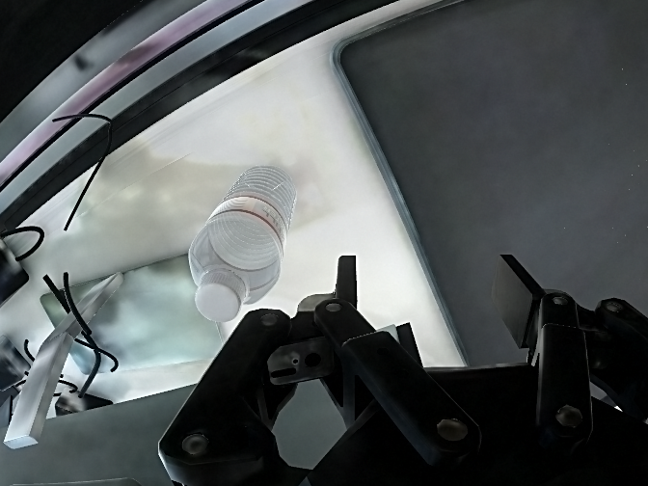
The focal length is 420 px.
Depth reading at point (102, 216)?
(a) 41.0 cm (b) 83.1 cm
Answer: a
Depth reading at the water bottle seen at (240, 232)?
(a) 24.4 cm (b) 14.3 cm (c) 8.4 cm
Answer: a
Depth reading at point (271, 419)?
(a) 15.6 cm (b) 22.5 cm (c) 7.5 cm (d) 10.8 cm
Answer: d
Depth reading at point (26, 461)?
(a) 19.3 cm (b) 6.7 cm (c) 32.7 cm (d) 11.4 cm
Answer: c
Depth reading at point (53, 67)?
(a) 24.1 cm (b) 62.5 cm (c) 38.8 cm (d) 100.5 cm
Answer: d
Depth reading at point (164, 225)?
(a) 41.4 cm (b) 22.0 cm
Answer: a
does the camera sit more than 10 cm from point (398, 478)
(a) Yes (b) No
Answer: b
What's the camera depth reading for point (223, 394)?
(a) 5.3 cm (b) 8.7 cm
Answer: b
